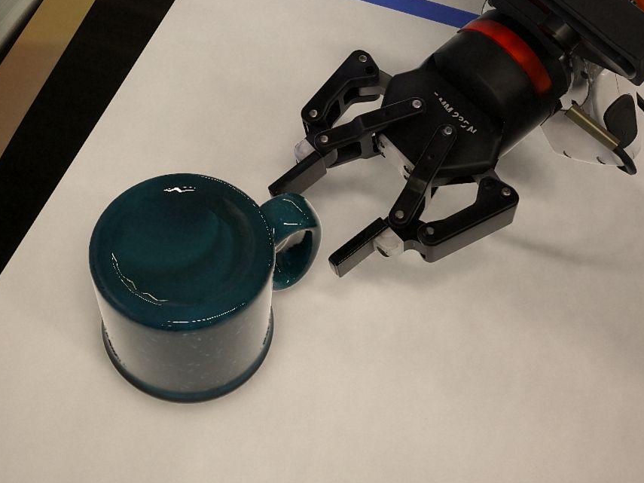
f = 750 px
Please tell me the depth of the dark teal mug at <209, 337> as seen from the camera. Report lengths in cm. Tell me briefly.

Around 37.3 cm.

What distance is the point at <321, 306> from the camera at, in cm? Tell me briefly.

Close to 47.8 cm.

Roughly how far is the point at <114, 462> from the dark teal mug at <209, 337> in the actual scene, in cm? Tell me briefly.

Straight line: 10.1 cm.

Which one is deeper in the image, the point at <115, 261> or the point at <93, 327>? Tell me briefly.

The point at <93, 327>, by depth.

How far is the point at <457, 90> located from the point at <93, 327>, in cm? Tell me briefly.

My estimate is 25.9 cm.

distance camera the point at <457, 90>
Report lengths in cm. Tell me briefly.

It's roughly 44.1 cm from the lens.

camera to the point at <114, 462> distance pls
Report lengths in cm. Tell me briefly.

I'd say 41.1 cm.

